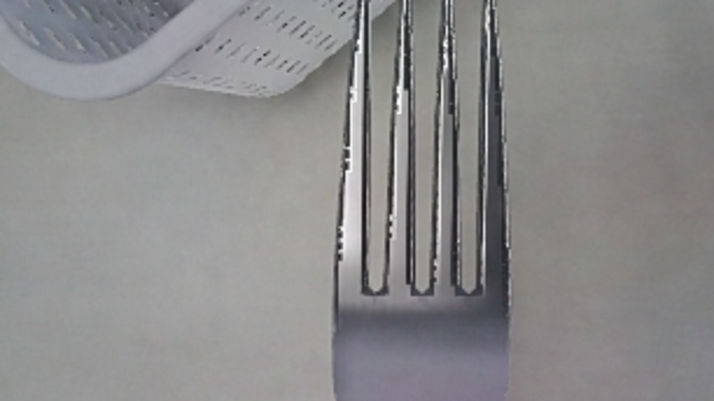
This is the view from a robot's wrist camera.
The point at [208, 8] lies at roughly 5.6 in from the camera.
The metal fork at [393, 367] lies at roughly 4.8 in from the camera.
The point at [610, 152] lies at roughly 8.7 in from the camera.
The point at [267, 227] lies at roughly 9.2 in from the camera.
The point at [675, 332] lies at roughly 8.5 in from the camera.
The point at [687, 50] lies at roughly 8.6 in from the camera.
